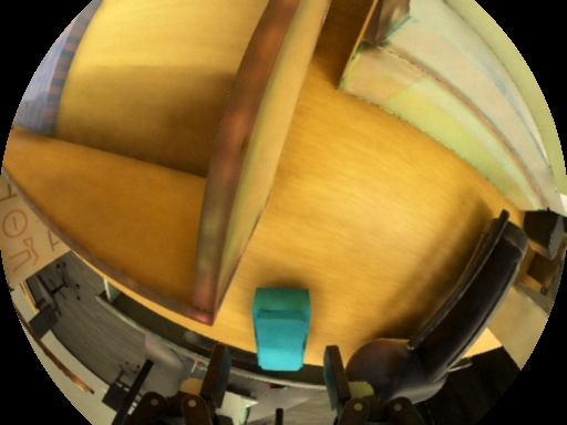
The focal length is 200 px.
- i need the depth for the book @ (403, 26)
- 3.0 cm.
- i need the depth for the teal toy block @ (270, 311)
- 9.5 cm.
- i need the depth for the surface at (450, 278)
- 11.1 cm.
